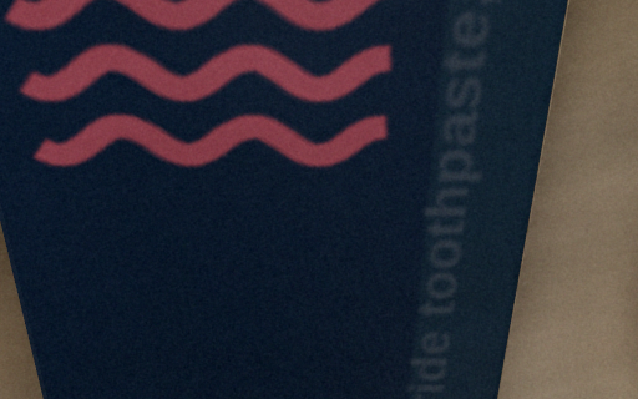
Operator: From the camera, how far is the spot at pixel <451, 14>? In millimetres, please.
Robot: 73 mm.
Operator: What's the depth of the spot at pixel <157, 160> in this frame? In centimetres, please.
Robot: 8.1 cm.
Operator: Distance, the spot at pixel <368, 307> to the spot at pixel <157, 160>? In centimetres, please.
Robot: 2.7 cm.
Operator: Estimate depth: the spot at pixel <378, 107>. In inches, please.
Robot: 3.1 in.
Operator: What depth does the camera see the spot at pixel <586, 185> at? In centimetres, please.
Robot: 11.7 cm.
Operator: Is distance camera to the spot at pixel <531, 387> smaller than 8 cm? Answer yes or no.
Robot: No.
